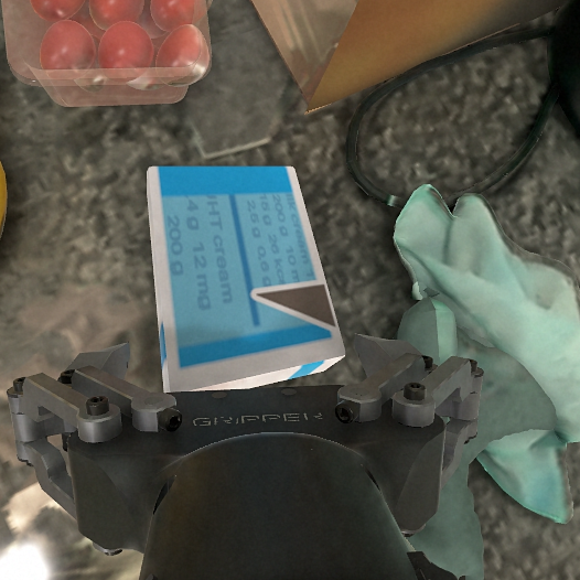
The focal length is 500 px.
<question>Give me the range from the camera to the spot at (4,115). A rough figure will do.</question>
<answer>~26 cm</answer>
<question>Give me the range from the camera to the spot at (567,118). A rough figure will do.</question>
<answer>~35 cm</answer>
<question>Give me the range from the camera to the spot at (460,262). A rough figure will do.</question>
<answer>~27 cm</answer>
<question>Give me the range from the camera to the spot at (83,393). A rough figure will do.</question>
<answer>~14 cm</answer>
